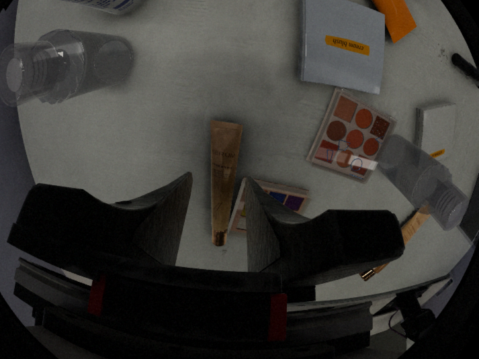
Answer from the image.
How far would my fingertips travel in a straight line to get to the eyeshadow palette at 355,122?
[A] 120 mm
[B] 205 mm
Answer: A
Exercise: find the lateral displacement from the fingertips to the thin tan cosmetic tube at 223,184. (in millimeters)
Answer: right 3 mm
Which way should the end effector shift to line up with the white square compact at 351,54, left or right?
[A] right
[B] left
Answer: A
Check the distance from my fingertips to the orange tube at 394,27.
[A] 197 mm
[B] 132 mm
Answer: A
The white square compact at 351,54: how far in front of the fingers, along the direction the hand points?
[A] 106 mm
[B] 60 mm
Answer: B
